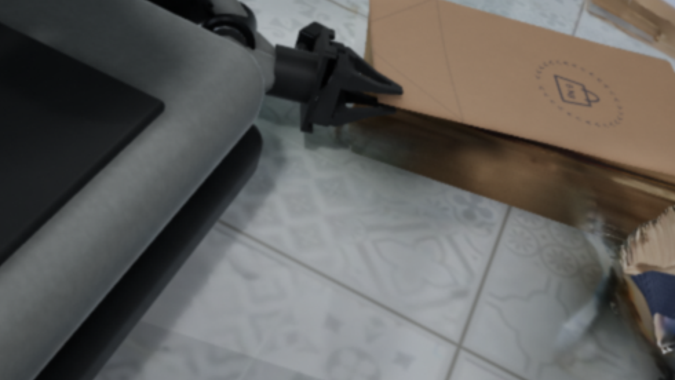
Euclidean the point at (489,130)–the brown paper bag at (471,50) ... 7 inches
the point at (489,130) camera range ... 36 inches
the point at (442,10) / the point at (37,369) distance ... 31 inches
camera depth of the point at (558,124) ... 38 inches
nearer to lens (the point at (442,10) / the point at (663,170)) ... the point at (663,170)
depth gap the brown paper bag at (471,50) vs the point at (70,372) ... 20 inches
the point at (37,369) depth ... 18 inches
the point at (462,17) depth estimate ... 43 inches
